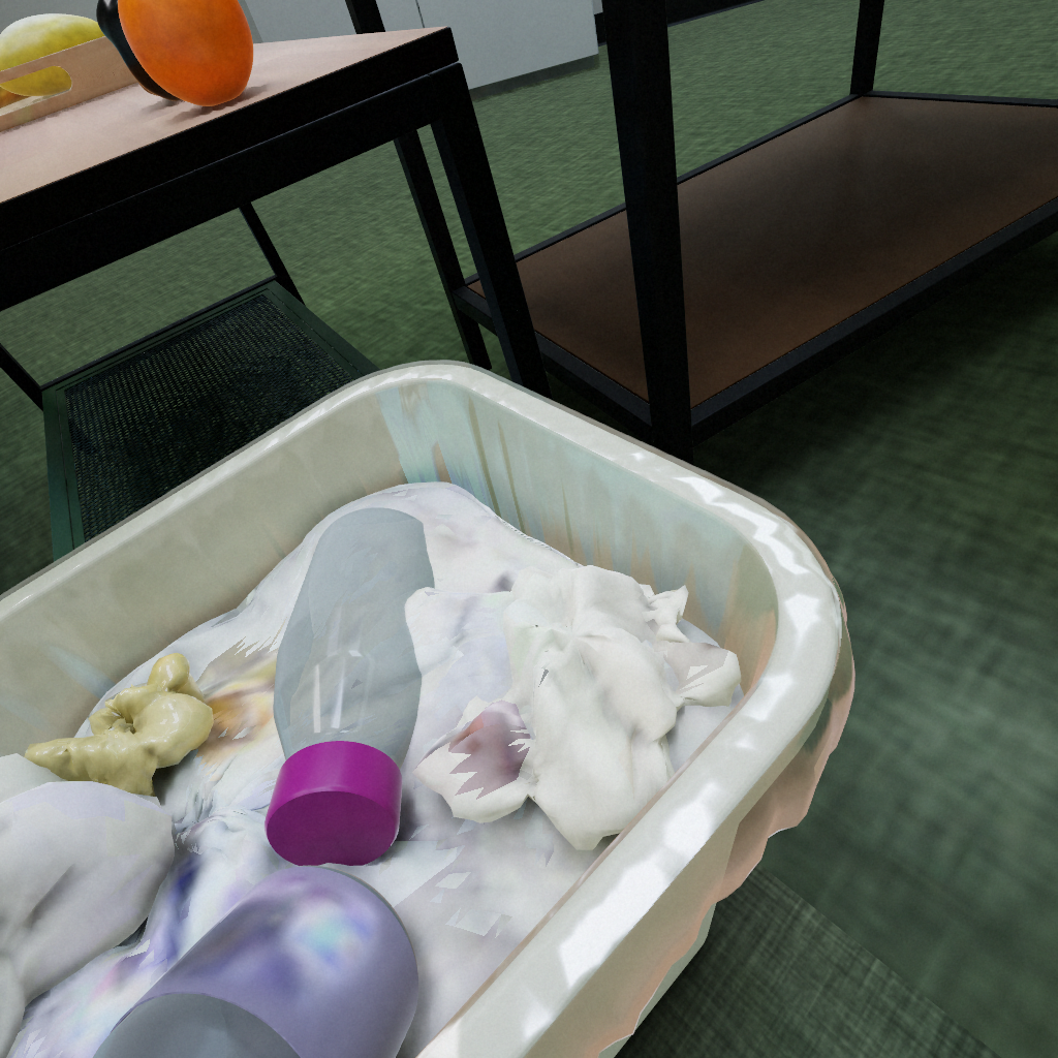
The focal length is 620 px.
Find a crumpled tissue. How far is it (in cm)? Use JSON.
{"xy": [586, 711], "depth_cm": 15.3}
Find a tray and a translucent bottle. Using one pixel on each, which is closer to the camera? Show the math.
Tray: at (101, 57), depth ≈ 54.9 cm
Translucent bottle: at (324, 785), depth ≈ 15.7 cm
Depths: 15.7 < 54.9
Closer to the camera: translucent bottle
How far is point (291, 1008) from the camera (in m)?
0.114
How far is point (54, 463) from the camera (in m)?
0.813
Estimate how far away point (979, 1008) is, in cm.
35.6
